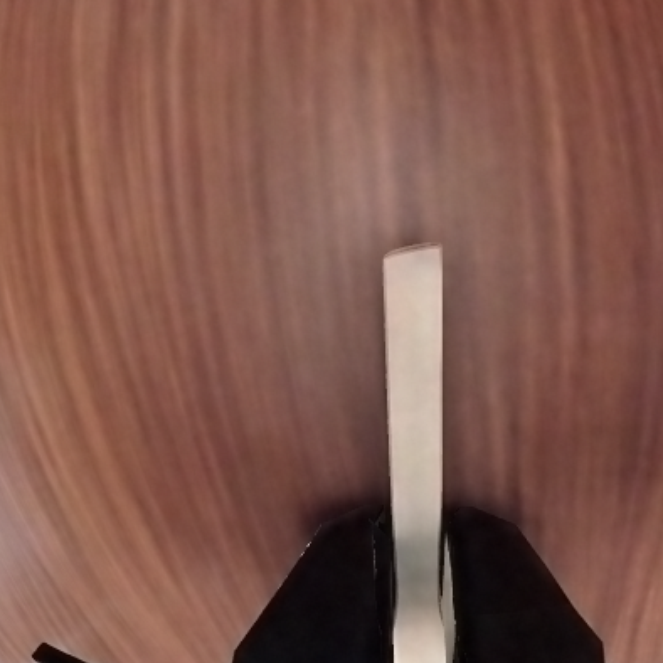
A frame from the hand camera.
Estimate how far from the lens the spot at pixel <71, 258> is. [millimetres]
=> The camera is 74 mm from the spot at pixel <71, 258>.
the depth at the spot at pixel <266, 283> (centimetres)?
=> Roughly 6.9 cm.
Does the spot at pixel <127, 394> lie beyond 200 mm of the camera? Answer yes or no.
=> No.
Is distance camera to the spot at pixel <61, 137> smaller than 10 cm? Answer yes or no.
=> Yes.
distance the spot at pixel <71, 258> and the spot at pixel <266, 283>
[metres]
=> Around 0.038 m.
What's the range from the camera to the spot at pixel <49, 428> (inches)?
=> 3.4 in, roughly.
